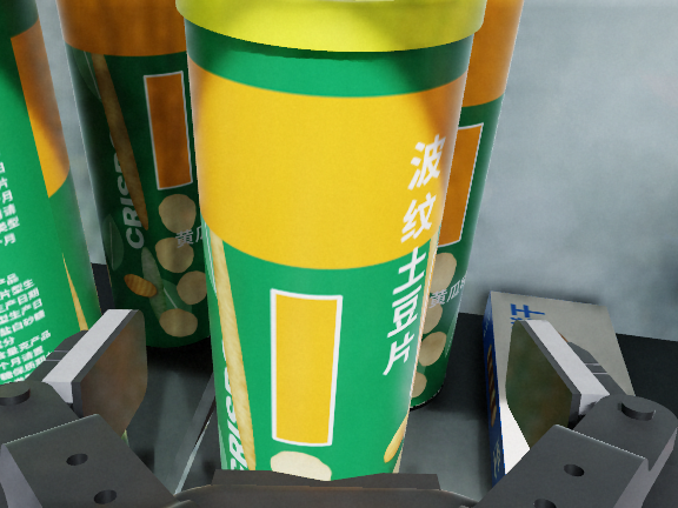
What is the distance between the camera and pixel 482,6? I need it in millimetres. 133
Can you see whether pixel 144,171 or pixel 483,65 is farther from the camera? pixel 144,171
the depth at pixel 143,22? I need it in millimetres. 260
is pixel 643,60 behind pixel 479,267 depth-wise nope
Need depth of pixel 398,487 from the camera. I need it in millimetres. 85
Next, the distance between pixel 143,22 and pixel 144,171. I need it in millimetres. 69
